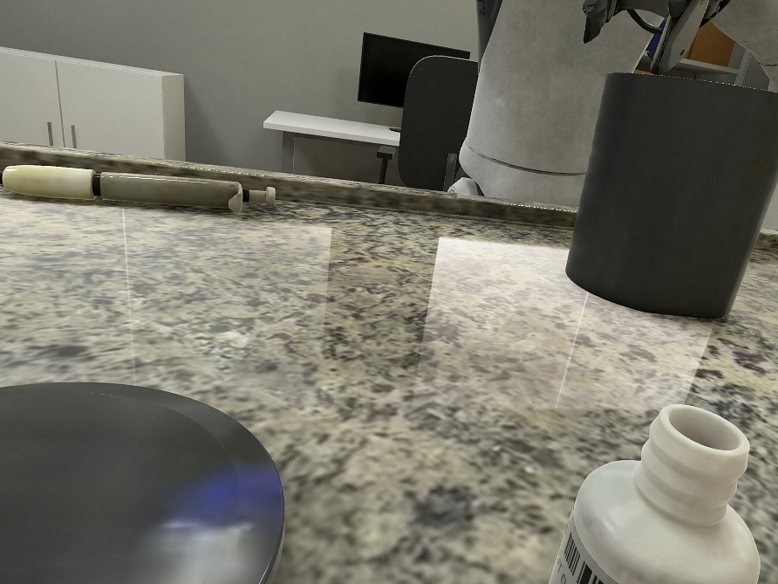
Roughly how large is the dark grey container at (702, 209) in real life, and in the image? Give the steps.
Actual span ≈ 16.0 cm
Opposite edges: (659, 314), (708, 81)
Span in pixels = √((708 − 659)² + (314 − 81)²) = 238 px
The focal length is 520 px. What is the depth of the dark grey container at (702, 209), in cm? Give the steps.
Depth = focal length × actual span / span in pixels = 520 × 16.0 / 238 = 35.0 cm
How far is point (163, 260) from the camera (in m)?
0.341
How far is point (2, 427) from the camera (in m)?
0.157
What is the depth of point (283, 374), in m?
0.237
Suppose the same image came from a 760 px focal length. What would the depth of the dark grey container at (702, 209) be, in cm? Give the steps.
Depth = focal length × actual span / span in pixels = 760 × 16.0 / 238 = 51.1 cm
